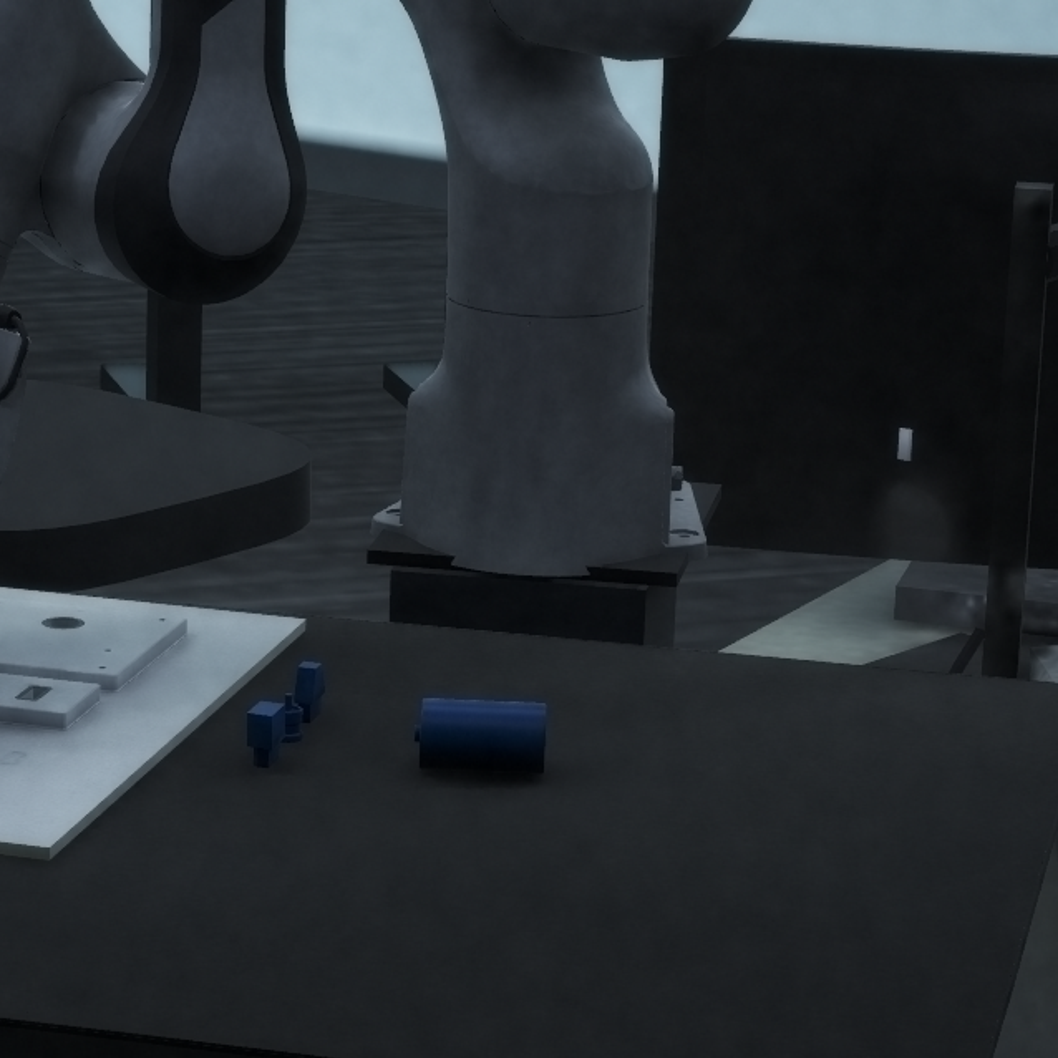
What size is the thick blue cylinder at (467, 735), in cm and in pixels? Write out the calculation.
Physical size ≈ 6.2 cm
Opposite edges: (414, 733), (545, 738)
Size in the image = √((545 − 414)² + (738 − 733)²) = 131 px
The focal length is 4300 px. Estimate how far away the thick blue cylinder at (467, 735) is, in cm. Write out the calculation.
Depth = focal length × physical size / size in the image = 4300 × 6.2 / 131 = 203.5 cm
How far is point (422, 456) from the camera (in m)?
2.367
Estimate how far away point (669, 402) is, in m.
3.028
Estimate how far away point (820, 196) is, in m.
2.945
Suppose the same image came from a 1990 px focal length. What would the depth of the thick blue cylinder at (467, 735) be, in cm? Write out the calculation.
Depth = focal length × physical size / size in the image = 1990 × 6.2 / 131 = 94.2 cm
